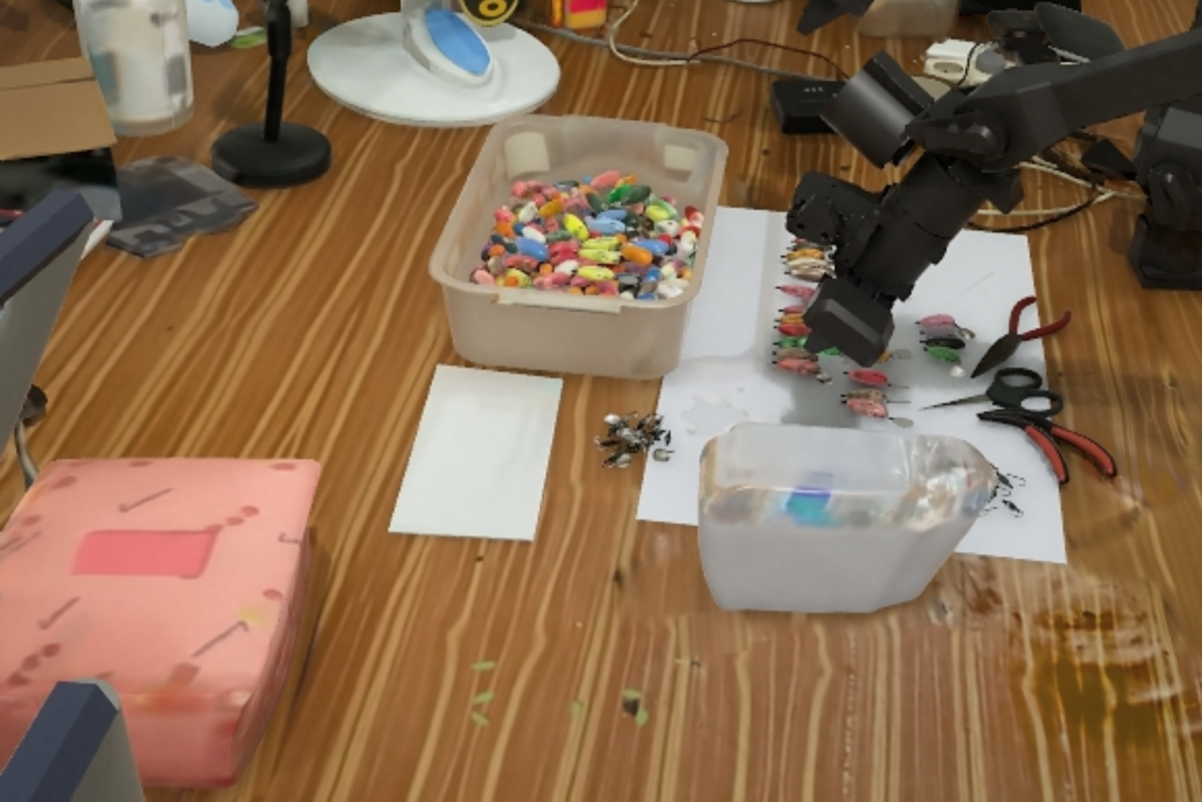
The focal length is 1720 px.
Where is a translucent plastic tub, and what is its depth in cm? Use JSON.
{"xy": [536, 144], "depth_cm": 158.8}
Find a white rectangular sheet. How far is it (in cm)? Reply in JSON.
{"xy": [447, 489], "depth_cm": 125.5}
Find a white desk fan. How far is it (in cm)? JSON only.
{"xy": [399, 86], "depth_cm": 176.1}
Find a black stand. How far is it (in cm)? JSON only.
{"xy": [252, 152], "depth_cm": 161.6}
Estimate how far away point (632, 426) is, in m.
1.344
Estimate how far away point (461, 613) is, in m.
1.151
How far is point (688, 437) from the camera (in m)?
1.335
